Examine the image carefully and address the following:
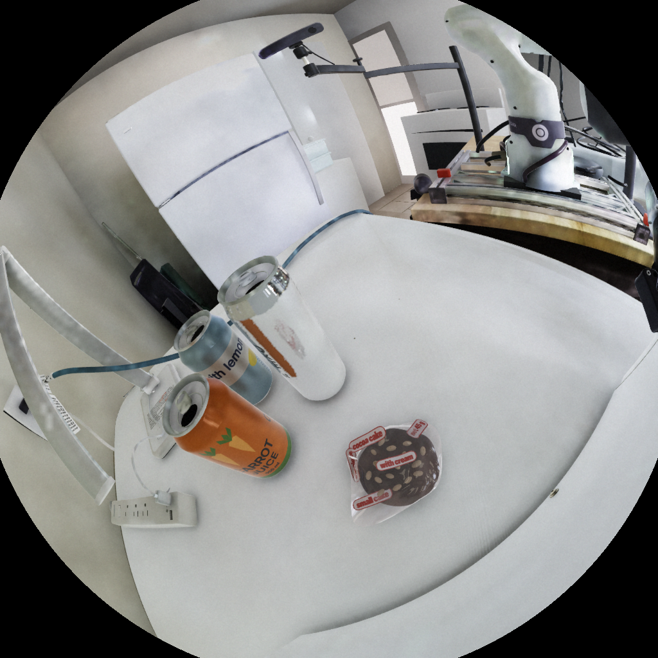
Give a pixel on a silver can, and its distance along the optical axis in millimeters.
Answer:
(281,330), 176 millimeters

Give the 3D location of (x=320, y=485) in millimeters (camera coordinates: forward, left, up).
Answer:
(194, 8, -146)

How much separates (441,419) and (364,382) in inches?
3.56

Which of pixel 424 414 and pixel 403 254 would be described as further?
pixel 403 254

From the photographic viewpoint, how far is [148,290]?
4.079 ft

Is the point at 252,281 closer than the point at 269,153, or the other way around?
the point at 252,281

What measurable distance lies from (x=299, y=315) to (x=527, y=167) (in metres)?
0.503

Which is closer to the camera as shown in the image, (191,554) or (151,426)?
(191,554)

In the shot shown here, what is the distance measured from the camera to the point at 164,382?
371mm

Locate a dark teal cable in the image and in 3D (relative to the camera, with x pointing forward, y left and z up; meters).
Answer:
(57, 374), at (0.200, 0.417, -0.071)

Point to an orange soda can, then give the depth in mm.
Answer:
(227, 435), 153 mm

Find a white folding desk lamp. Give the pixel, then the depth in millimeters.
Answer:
[97,475], 98 millimeters

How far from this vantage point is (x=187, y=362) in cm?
21.3

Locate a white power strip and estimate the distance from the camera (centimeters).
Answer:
(168,515), 18.0 centimeters

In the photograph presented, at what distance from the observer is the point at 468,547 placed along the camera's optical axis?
11.1 cm

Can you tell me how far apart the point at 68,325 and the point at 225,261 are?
34.12 inches

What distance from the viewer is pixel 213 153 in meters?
0.748

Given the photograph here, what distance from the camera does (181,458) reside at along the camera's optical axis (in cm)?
26.7

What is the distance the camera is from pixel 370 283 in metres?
0.357

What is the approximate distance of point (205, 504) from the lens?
210 millimetres

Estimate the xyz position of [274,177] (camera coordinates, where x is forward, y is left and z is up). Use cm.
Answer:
(95.3, 25.0, 69.6)

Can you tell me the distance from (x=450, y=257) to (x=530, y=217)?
0.708 feet
